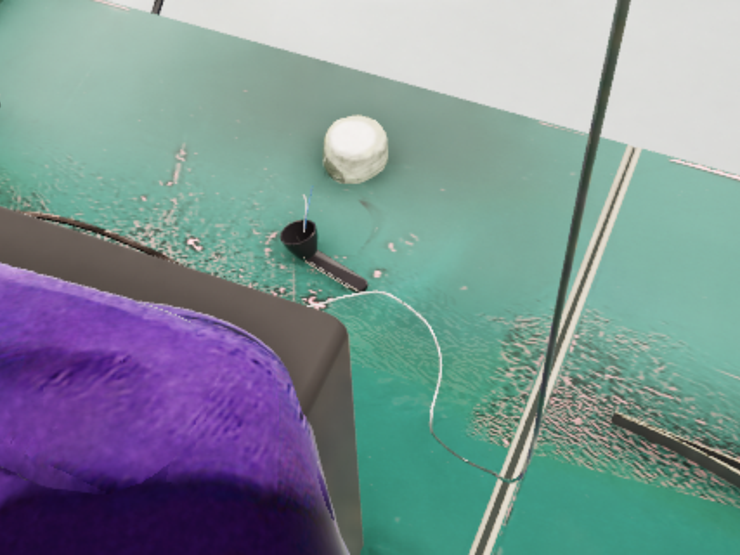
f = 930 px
Input: What's the camera depth reading for the dark grey wire near (619,33) (cm)? Answer in JSON.
Output: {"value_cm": 5.2}
Input: What's the camera depth reading for the white short cylinder near (366,151) (cm)? Answer in JSON.
Output: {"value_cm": 34.8}
Input: What's the camera depth reading for the point at (728,441) (cm)? Answer in JSON.
Output: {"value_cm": 28.8}
Input: What's the camera depth reading for the point at (420,479) (cm)? Answer in JSON.
Output: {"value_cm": 28.2}
Input: What's the camera depth reading for the point at (503,463) (cm)? Answer in JSON.
Output: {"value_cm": 28.5}
Input: What's the camera depth reading for the point at (418,247) (cm)? Answer in JSON.
Output: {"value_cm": 33.6}
